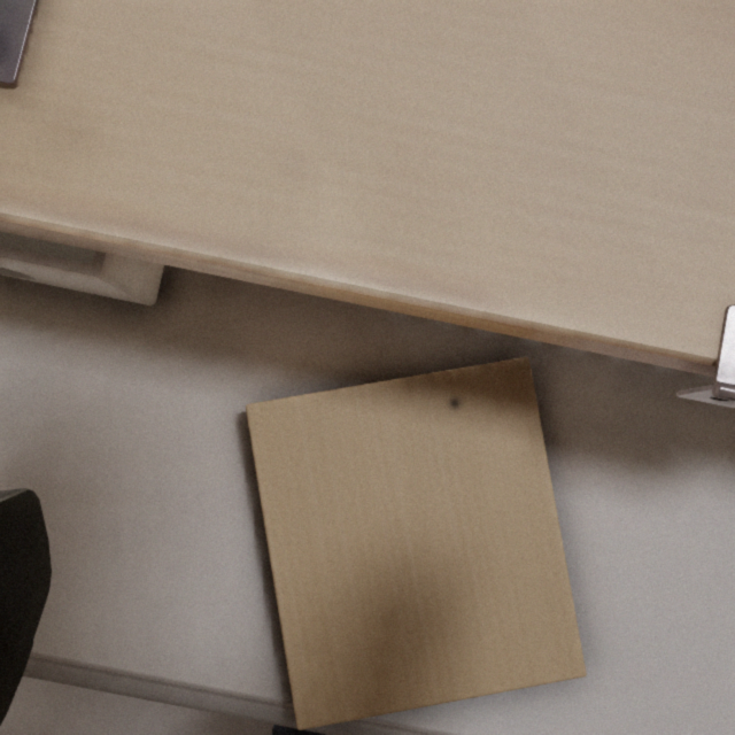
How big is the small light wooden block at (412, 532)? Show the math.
Real span ≈ 8.0 cm
Edges: (386, 380), (442, 703)
Span in pixels = √((442 - 386)² + (703 - 380)²) = 328 px
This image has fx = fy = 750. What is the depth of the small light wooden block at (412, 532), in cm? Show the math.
Distance = focal length × real span / span in pixels = 750 × 8.0 / 328 = 18.3 cm
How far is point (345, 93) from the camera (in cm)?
13.9
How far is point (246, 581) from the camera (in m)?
0.195
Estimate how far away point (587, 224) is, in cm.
13.9
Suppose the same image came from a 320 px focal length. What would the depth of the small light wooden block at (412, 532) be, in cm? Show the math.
Distance = focal length × real span / span in pixels = 320 × 8.0 / 328 = 7.8 cm
